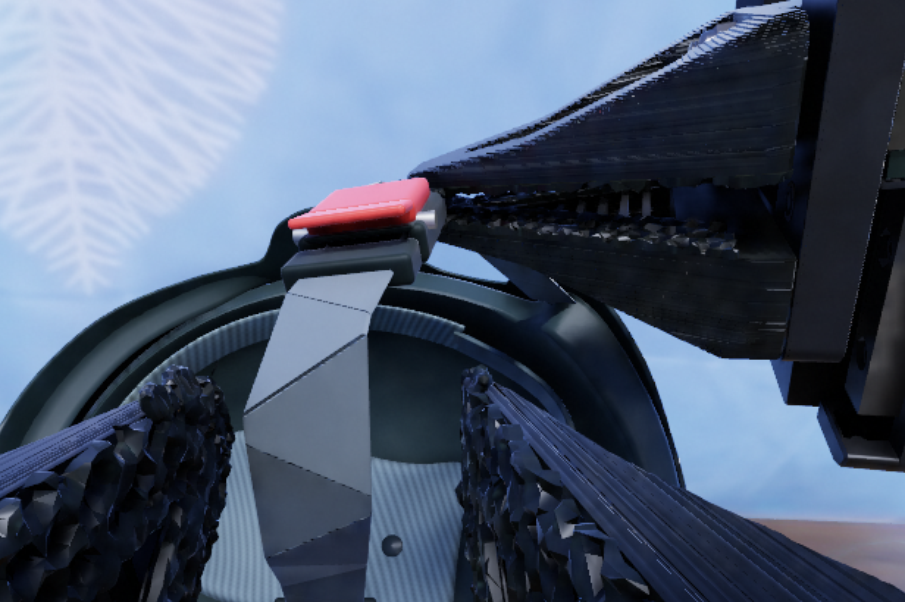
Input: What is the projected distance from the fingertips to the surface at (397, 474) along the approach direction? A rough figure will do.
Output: About 15 centimetres
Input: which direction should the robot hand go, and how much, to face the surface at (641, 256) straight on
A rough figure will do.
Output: Right by 5 centimetres, up by 1 centimetre
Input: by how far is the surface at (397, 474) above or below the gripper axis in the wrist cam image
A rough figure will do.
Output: Down by 16 centimetres
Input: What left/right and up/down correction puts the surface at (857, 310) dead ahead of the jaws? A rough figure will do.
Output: Right by 9 centimetres, up by 0 centimetres
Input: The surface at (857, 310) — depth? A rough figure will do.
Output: About 10 centimetres
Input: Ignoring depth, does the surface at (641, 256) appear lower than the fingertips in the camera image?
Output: No
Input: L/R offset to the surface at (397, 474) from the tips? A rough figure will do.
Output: Right by 1 centimetre
